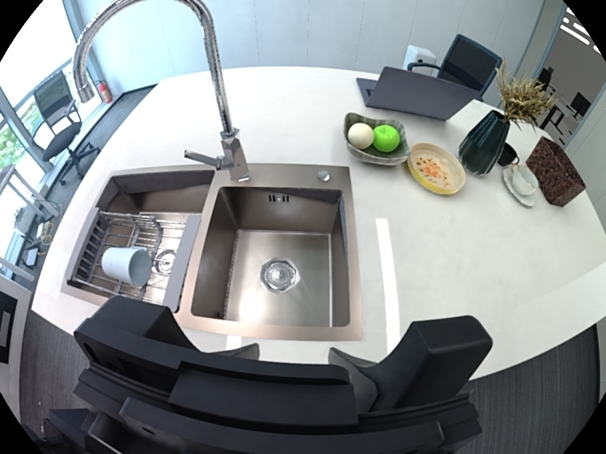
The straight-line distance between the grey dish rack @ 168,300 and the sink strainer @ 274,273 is 309 millimetres.
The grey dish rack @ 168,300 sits 398 millimetres from the camera.
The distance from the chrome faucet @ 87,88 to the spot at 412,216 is 647 millimetres.
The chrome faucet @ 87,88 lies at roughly 175 millimetres from the camera.
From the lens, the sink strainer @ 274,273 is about 647 millimetres away.
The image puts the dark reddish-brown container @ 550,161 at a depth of 529 millimetres.
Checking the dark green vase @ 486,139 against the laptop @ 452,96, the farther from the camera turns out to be the laptop.
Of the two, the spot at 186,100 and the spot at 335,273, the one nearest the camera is the spot at 335,273.
